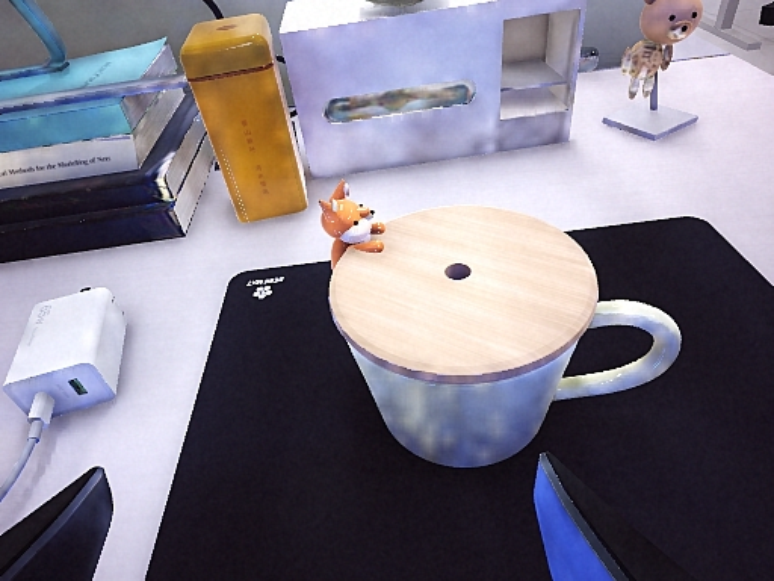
Operator: How far is the yellow box-shaped container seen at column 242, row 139 from the fingertips, broken down into sideways, up-down and forward-back? No need to be exact.
Robot: left 8 cm, then up 2 cm, then forward 29 cm
Operator: How far is the turquoise book seen at column 40, row 127 from the fingertips, broken down into sideways, up-down and forward-back? No need to be exact.
Robot: left 24 cm, then up 3 cm, then forward 32 cm
Operator: How far does the point at column 215, row 375 sit to either side of the jaws? No need to be exact.
Robot: left 8 cm
Operator: How far is the wooden mug lid seen at column 495, row 309 laterally from where the fingertips are? No need to be exact.
Robot: right 5 cm
Operator: left/right distance from the fingertips to the dark book seen at column 105, row 223
No need to be exact.
Robot: left 19 cm
Operator: Am I to the right of the white charger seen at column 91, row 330, meaning I should slide left? Reply YES or NO.
Robot: YES
